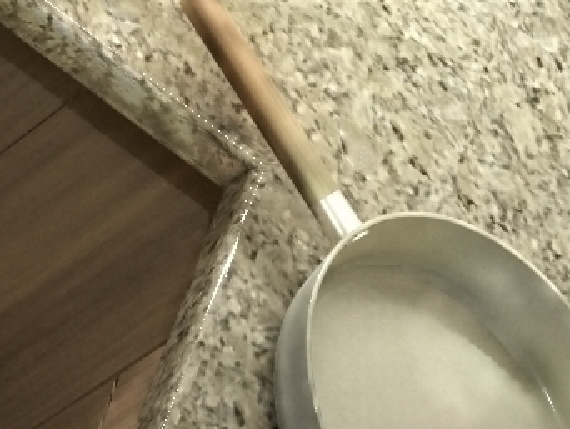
How far does the camera sit from the point at [25, 261] (metres)? Number only.
Answer: 2.54
What depth would a depth sensor at the camera report for the point at [22, 164] (metres)? Number only.
Answer: 2.47
From the camera, how far is the point at [97, 294] (metres)? Number only.
Answer: 2.55
Checking: how far is the point at [239, 59] from my camera right now (metres)? Number only.
Answer: 2.33
closest to cam between the point at [159, 428] and the point at [10, 403]?
Answer: point at [159, 428]
Based on this photo, what's the distance between the white pan at [415, 346] and the point at [159, 428] (metres)? Number only.
Answer: 0.24
Along the viewing direction, how far away is the white pan at [415, 346] (metres)? Number only.
Answer: 2.39
please estimate depth for the point at [499, 149]
Answer in metres. Number only.
Answer: 2.55
